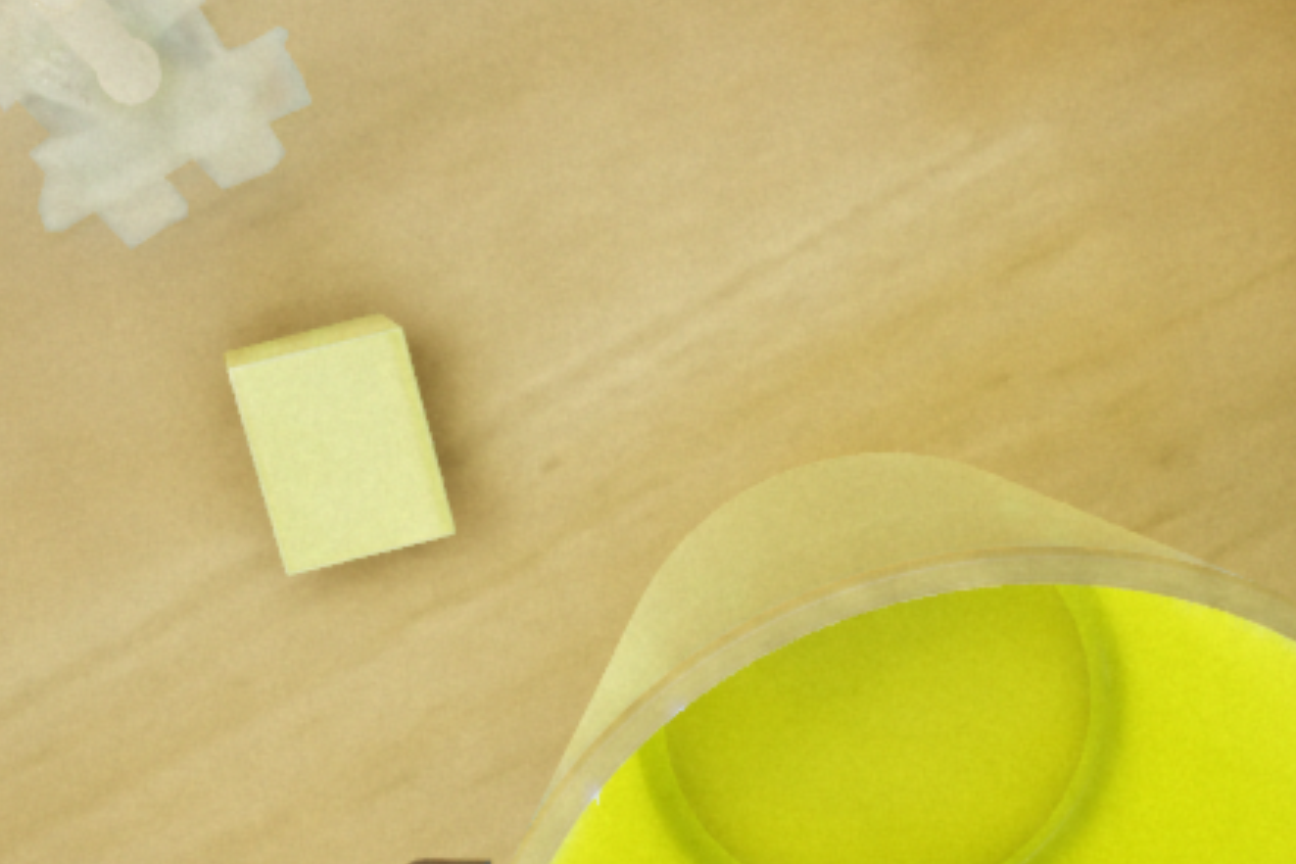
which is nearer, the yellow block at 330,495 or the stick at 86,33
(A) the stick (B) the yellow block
(A)
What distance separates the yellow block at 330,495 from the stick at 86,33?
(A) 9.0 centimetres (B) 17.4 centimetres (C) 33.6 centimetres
(A)
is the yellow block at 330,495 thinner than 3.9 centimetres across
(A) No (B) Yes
(B)
